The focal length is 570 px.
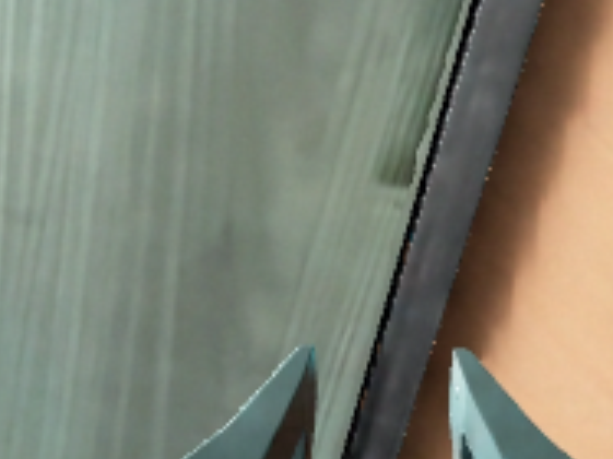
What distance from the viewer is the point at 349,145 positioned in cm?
20.7

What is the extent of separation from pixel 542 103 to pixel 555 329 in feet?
0.315

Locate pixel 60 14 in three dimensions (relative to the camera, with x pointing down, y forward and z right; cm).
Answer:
(-7.9, 20.8, -8.6)

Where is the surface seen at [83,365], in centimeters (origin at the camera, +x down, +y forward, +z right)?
(5.4, 25.2, -8.9)

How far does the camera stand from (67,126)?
22.1 centimetres

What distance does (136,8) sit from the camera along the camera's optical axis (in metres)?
0.203

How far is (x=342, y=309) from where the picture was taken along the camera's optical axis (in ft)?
0.745

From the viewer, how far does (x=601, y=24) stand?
0.194 meters

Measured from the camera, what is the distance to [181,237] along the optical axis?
0.747 ft

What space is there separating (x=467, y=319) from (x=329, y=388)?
0.064 meters

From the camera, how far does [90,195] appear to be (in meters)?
0.228

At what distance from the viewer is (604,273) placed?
0.226 metres

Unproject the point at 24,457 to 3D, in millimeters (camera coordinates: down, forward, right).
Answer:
(96, 270, -119)

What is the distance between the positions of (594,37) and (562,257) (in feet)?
0.286

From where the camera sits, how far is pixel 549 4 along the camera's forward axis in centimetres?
19.5
